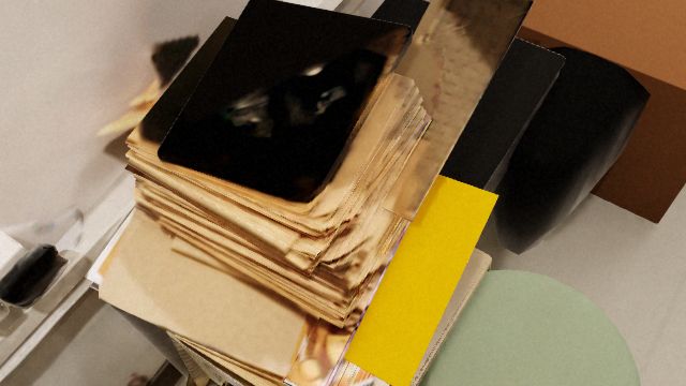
what is distance of the spot at pixel (114,326) to the camera
=> The scene depth at the spot at pixel (114,326) is 1273 millimetres.
So how far is the spot at pixel (286,369) from the spot at pixel (114,326)?
=> The actual distance between the spot at pixel (286,369) and the spot at pixel (114,326) is close to 522 millimetres.
Which one is deeper in the image, the spot at pixel (286,369) or the spot at pixel (185,29)?
=> For the spot at pixel (185,29) versus the spot at pixel (286,369), the deeper object is the spot at pixel (185,29).
For this image, determine the depth of the spot at pixel (285,376).
=> The depth of the spot at pixel (285,376) is 885 millimetres.
Looking at this photo, what's the depth of the spot at pixel (204,204)?
=> Relative to the camera, the spot at pixel (204,204) sits at a depth of 922 millimetres.
How far into the scene is the spot at pixel (397,54), counting from the camera?
=> Along the camera's viewing axis, the spot at pixel (397,54) is 956 millimetres out.
Depth of the spot at pixel (163,311) from the viewer?
=> The distance between the lens and the spot at pixel (163,311) is 945 millimetres.
